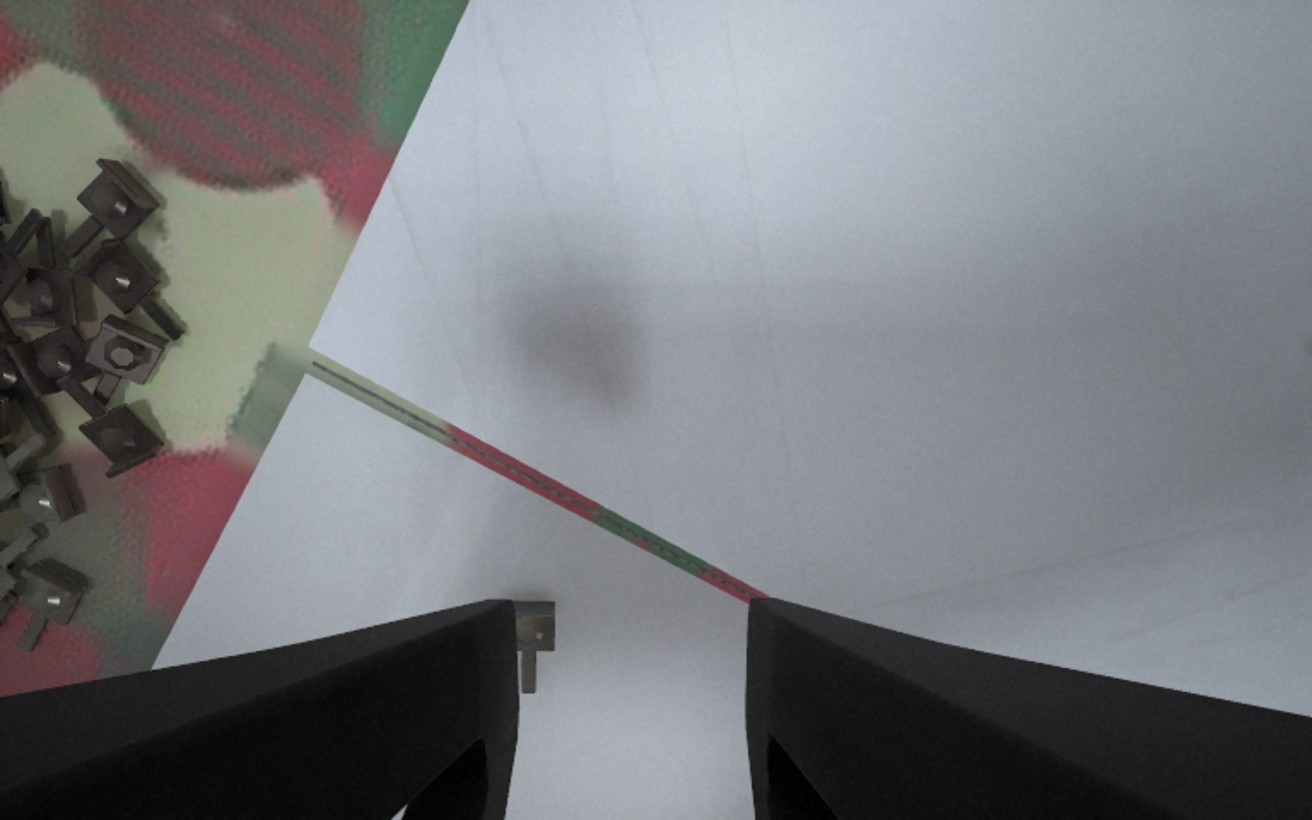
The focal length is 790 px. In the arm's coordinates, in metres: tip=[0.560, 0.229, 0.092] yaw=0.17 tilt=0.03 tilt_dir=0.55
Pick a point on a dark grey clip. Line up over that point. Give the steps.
Dark grey clip: pixel (58, 588)
Going straight down, the gripper lands at: (633, 517)
Gap right in the image ≈ -0.087 m
Gap up in the image ≈ -0.010 m
Image right, in the arm's axes = (cos(yaw), sin(yaw)) = (cos(0.17), sin(0.17)) = (0.986, 0.169)
Image up, in the arm's axes = (-sin(yaw), cos(yaw)) = (-0.169, 0.986)
Move = gap right · image right + gap up · image up = -0.087 · (0.986, 0.169) + (-0.010) · (-0.169, 0.986) = (-0.084, -0.025) m
Target = tip + move = (0.560, 0.229) + (-0.084, -0.025) = (0.476, 0.204) m
Length of the move = √((-0.084)² + (-0.025)²) = 0.088 m
Lined up before the move (within 0.02 m)? 0.088 ≥ 0.02, so no
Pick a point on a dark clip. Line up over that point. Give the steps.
Dark clip: pixel (105, 200)
Going straight down, the gripper lands at: (633, 517)
Gap right in the image ≈ -0.072 m
Gap up in the image ≈ 0.047 m
Image right, in the arm's axes = (cos(yaw), sin(yaw)) = (cos(0.17), sin(0.17)) = (0.986, 0.169)
Image up, in the arm's axes = (-sin(yaw), cos(yaw)) = (-0.169, 0.986)
Move = gap right · image right + gap up · image up = -0.072 · (0.986, 0.169) + 0.047 · (-0.169, 0.986) = (-0.079, 0.034) m
Target = tip + move = (0.560, 0.229) + (-0.079, 0.034) = (0.481, 0.263) m
Length of the move = √((-0.079)² + 0.034²) = 0.086 m
Lined up before the move (within 0.02 m)? 0.086 ≥ 0.02, so no
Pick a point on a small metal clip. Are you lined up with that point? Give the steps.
Small metal clip: pixel (537, 624)
Going straight down, the gripper lands at: (633, 517)
Gap right in the image ≈ -0.015 m
Gap up in the image ≈ -0.016 m
Image right, in the arm's axes = (cos(yaw), sin(yaw)) = (cos(0.17), sin(0.17)) = (0.986, 0.169)
Image up, in the arm's axes = (-sin(yaw), cos(yaw)) = (-0.169, 0.986)
Move = gap right · image right + gap up · image up = -0.015 · (0.986, 0.169) + (-0.016) · (-0.169, 0.986) = (-0.012, -0.018) m
Target = tip + move = (0.560, 0.229) + (-0.012, -0.018) = (0.548, 0.211) m
Length of the move = √((-0.012)² + (-0.018)²) = 0.022 m
Lined up (within 0.02 m)? 0.022 ≥ 0.02, so no
